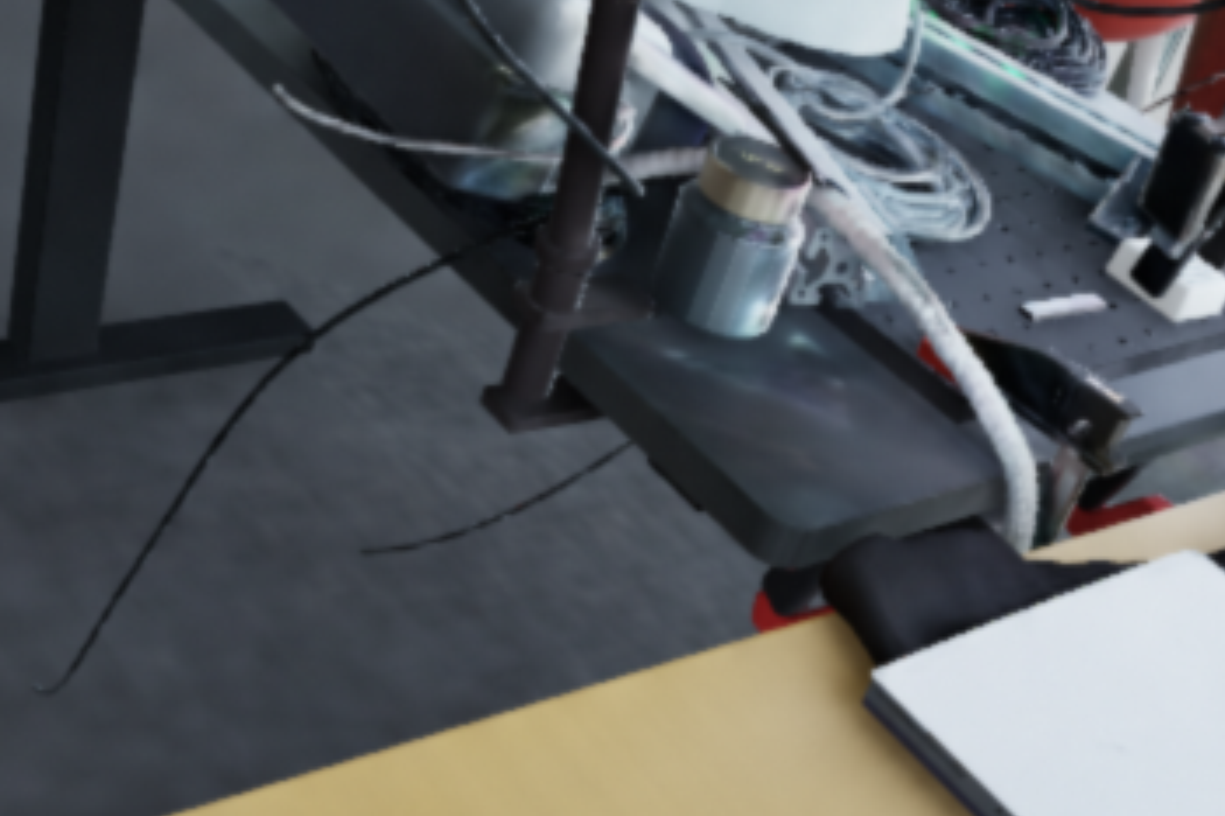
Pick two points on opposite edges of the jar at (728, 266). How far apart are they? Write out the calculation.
Physical size ≈ 5.7 cm
Edge pixels: (661, 242), (783, 287)
Size in pixels = √((783 − 661)² + (287 − 242)²) = 130 px
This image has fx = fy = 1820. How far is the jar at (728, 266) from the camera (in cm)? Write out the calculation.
Distance from the camera = focal length × physical size ÷ size in pixels = 1820 × 5.7 ÷ 130 = 79.8 cm
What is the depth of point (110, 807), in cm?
146.4
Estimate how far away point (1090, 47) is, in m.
1.200
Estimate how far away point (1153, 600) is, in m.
0.702
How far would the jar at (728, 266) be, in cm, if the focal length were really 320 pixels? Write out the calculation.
Distance from the camera = focal length × physical size ÷ size in pixels = 320 × 5.7 ÷ 130 = 14.0 cm
